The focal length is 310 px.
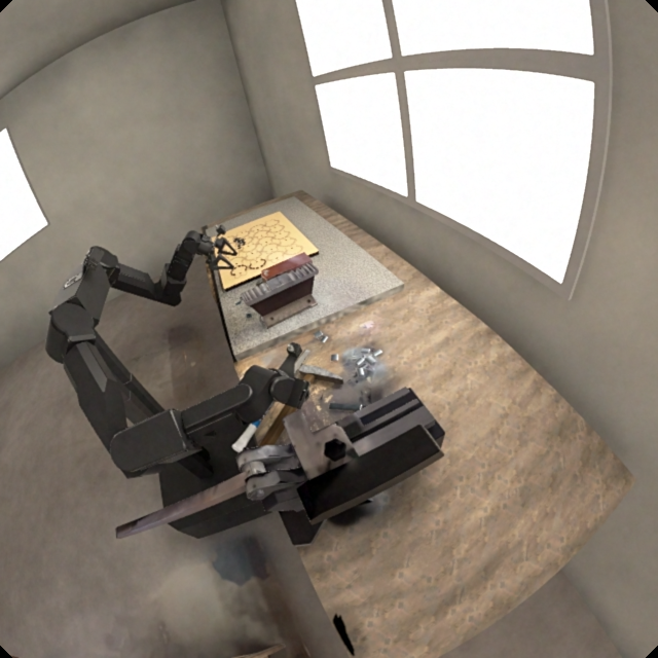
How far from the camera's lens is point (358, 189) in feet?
5.046

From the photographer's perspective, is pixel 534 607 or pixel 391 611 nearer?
pixel 391 611

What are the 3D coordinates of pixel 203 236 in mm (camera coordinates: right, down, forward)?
(-446, -326, 1021)

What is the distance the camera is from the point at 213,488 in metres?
0.520

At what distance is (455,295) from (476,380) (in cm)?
50.6

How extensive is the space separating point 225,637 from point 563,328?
1902 mm

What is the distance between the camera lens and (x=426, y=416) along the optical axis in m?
0.593

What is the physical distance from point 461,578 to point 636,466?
0.612m

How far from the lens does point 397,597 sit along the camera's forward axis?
0.423 m

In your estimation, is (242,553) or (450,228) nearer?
(450,228)

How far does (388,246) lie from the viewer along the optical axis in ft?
4.992

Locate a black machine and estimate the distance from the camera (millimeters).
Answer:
[335,453], 540 millimeters

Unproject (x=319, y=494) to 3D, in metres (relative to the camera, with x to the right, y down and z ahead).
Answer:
(-0.017, 0.285, 0.493)

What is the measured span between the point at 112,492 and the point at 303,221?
215.1 centimetres

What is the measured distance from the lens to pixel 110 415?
52.9 cm

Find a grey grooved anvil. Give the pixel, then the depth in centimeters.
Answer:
[290, 296], 101.0 centimeters

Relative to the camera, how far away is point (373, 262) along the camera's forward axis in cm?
115.4

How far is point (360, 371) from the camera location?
0.829 meters

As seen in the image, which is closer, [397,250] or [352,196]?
[397,250]
